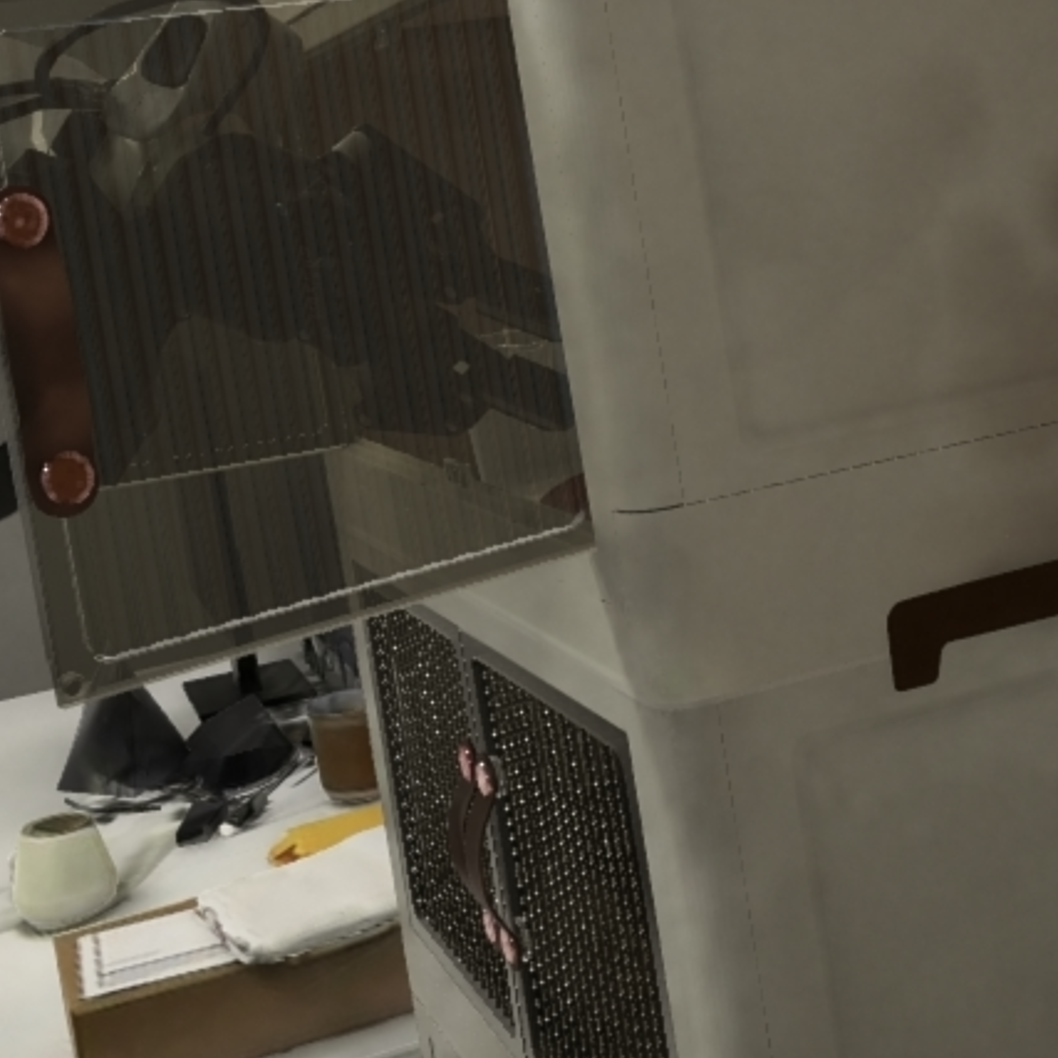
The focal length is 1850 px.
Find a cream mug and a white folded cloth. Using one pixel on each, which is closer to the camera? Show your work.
Cream mug: pixel (53, 851), depth ≈ 194.5 cm
White folded cloth: pixel (261, 905), depth ≈ 161.2 cm
Compare the depths: 161.2 < 194.5
Closer: white folded cloth
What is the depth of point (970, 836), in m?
0.62
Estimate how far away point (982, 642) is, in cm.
62.0
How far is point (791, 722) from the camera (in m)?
0.60
